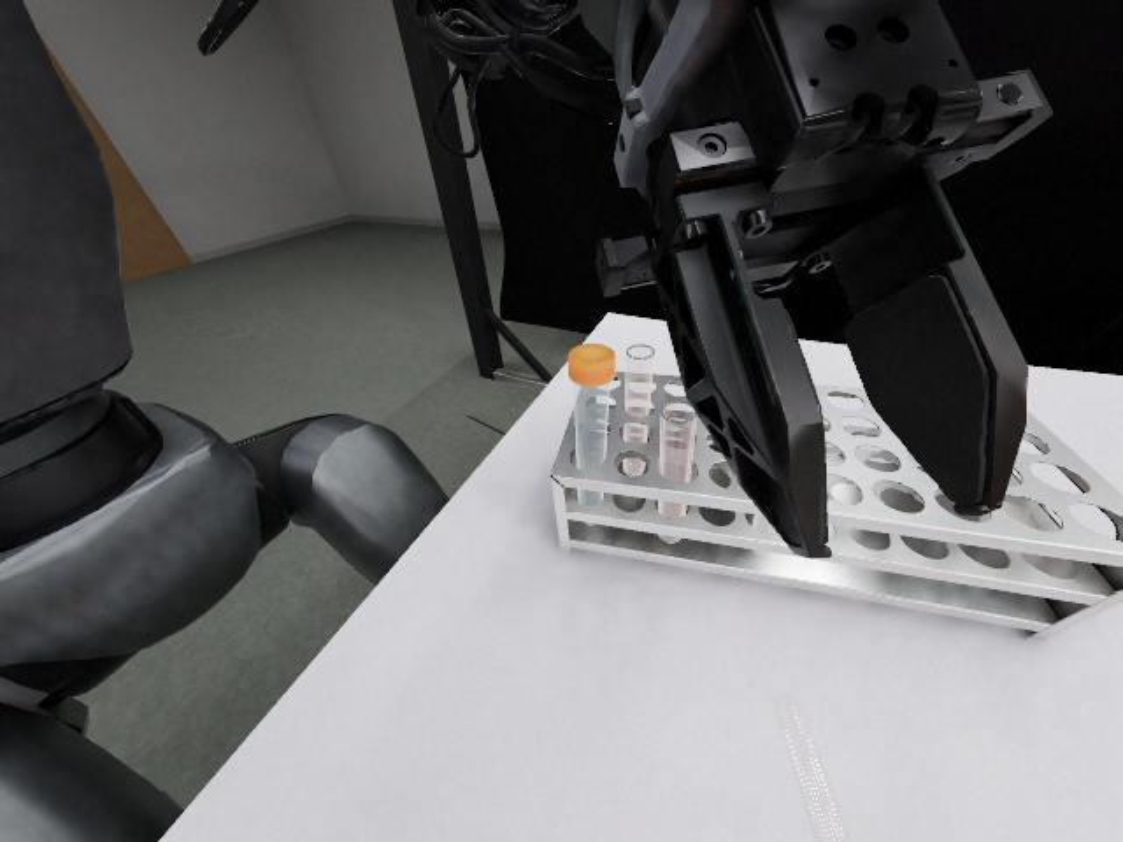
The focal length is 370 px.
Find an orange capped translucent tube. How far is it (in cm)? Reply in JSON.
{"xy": [588, 413], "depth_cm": 16.8}
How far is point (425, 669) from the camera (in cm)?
18.8
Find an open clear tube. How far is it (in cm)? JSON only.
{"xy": [636, 367], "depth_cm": 19.5}
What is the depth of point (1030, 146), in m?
0.673
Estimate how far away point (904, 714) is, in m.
0.162
